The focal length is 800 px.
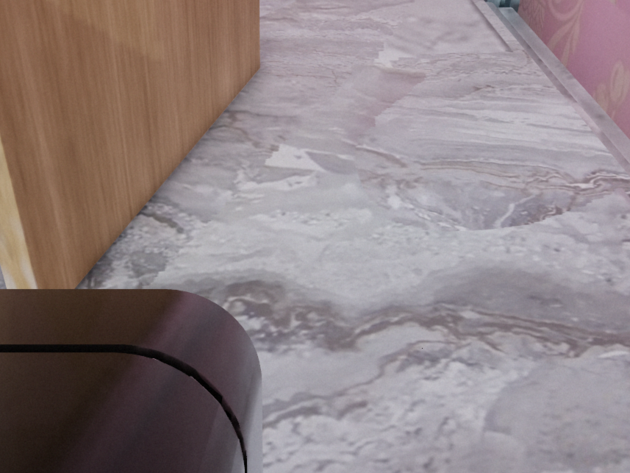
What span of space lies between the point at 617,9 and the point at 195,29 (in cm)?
27.0

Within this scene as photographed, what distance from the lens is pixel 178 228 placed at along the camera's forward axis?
30.4cm

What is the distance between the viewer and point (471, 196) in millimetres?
328

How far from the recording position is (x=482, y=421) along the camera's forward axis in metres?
0.234

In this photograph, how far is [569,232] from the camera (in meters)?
0.310

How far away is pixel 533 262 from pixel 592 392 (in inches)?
2.47

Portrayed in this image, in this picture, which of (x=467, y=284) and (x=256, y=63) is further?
(x=256, y=63)

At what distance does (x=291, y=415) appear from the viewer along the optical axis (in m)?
0.233

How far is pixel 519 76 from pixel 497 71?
12 millimetres

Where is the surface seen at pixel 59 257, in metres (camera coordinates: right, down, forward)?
(-0.083, 0.007, 0.259)

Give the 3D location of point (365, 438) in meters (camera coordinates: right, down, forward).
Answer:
(0.015, 0.058, 0.228)

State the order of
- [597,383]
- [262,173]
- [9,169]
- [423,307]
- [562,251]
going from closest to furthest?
[9,169] < [597,383] < [423,307] < [562,251] < [262,173]

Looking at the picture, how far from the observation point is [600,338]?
0.264 metres

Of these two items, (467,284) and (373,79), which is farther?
(373,79)

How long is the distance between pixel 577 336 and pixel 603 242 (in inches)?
2.25

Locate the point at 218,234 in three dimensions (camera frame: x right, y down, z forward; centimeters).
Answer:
(-3.6, -0.1, 30.2)

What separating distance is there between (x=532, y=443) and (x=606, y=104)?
0.314 m

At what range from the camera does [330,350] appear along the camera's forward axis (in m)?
0.255

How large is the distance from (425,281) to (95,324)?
260 mm

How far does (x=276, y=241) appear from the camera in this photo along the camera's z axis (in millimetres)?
299

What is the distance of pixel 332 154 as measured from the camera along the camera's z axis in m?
0.350

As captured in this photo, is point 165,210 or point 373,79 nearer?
point 165,210

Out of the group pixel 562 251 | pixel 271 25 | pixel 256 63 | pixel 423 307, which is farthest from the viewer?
pixel 271 25
